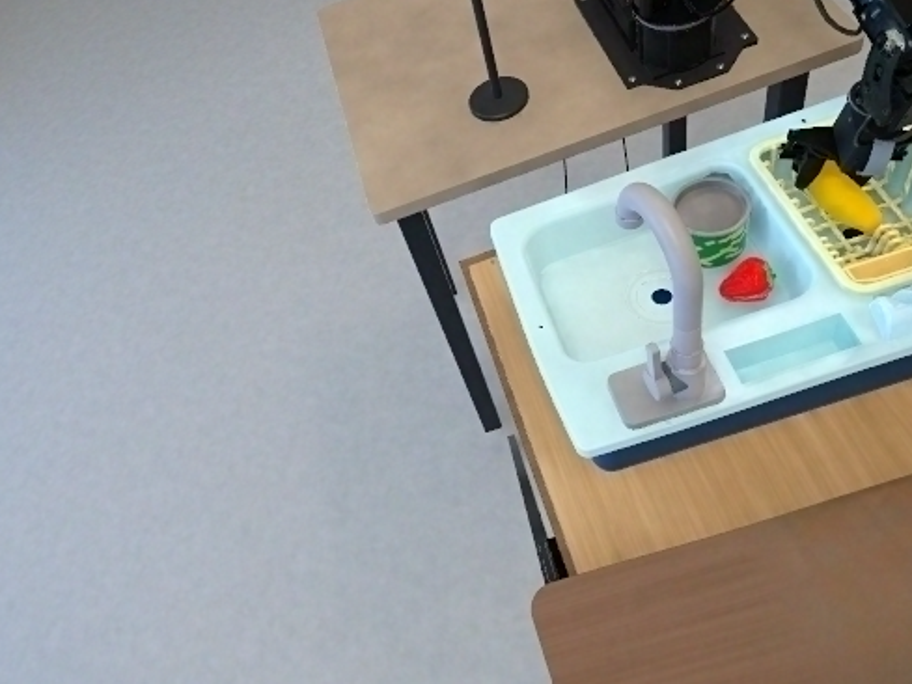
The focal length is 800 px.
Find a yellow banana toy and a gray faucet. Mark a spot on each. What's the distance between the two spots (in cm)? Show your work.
Yellow banana toy: pixel (866, 218), depth ≈ 66.6 cm
Gray faucet: pixel (677, 369), depth ≈ 57.9 cm
Difference across the image ≈ 22.4 cm
Depth difference = 66.6 - 57.9 = 8.7 cm
Total distance = √(difference across the image² + depth difference²) = √(22.4² + 8.7²) = 24.0 cm
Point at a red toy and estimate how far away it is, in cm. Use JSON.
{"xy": [758, 287], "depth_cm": 67.7}
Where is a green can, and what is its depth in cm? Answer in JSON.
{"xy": [709, 246], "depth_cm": 71.4}
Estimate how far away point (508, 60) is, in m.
1.05
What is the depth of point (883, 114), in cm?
59.1
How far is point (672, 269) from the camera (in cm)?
50.0
